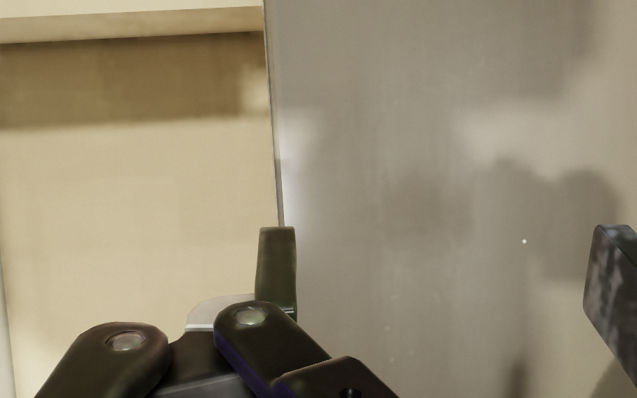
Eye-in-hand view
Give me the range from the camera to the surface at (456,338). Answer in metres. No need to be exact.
0.26
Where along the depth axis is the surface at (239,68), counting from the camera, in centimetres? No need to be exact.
41
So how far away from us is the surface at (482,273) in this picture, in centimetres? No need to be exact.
26
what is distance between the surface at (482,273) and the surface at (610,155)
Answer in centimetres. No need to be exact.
6
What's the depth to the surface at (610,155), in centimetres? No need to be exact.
26
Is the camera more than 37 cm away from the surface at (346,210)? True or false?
false
